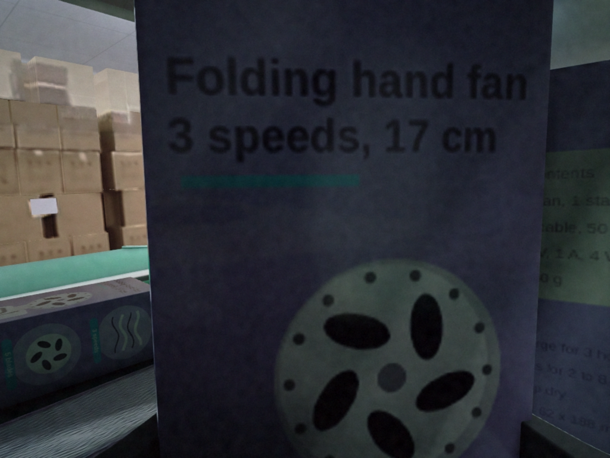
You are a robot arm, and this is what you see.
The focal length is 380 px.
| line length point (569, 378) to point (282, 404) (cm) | 11 |
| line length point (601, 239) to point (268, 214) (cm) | 11 |
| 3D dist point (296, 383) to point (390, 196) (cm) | 4 |
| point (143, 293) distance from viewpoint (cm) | 35 |
